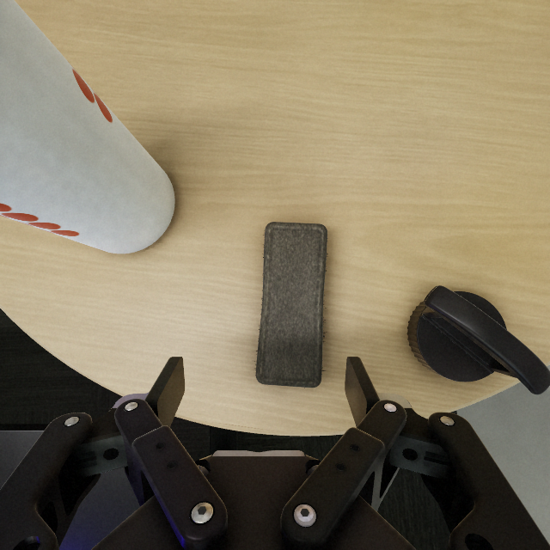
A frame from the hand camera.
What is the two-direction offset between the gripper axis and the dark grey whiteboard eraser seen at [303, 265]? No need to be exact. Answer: Adjust 3 cm right and 3 cm up.
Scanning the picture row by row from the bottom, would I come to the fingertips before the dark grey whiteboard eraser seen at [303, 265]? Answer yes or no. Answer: Yes.
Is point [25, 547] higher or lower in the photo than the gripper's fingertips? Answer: Point [25, 547] is lower in the photo.
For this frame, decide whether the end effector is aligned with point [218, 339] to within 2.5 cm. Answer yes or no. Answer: no
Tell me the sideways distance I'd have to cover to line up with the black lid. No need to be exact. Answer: 15 cm right, approximately.
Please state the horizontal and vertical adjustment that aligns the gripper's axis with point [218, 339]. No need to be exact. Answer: Go 4 cm left and 3 cm down.
